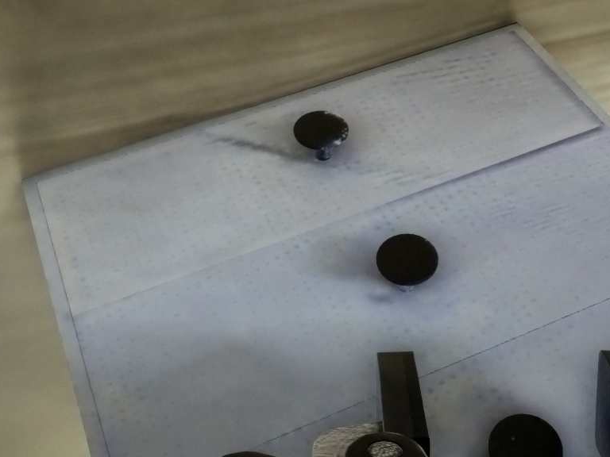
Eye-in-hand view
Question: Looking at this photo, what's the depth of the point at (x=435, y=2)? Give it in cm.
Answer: 25.3cm.

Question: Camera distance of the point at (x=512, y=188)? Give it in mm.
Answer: 224mm.

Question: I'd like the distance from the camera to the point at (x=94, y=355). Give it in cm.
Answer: 20.0cm.

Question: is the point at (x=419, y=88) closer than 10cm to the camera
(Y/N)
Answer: N.

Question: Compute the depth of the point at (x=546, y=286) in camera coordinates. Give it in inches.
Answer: 7.9in.

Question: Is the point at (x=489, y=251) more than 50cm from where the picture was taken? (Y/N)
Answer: N.

